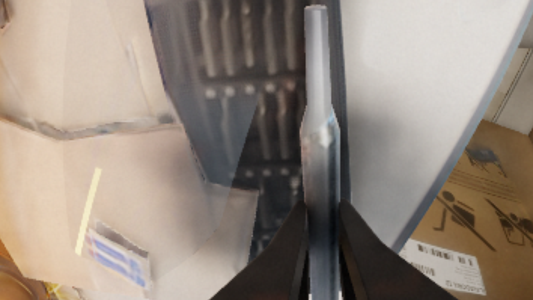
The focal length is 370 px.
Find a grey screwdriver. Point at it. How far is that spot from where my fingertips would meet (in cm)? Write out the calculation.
Where the fingertips would meet: at (322, 213), depth ~ 11.7 cm
Grey screwdriver: at (321, 127), depth ~ 9.4 cm
Forward = object depth - fingertip depth = 9.4 - 11.7 = -2.3 cm
Right of the fingertips ~ -0.1 cm
Down from the fingertips ~ -2.8 cm
Straight-line distance = sqrt(forward**2 + right**2 + down**2) = sqrt((-2.3)**2 + (-0.1)**2 + (-2.8)**2) = 3.6 cm
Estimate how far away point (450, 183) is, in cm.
70.5
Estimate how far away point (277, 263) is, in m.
0.072
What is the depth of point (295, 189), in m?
0.143
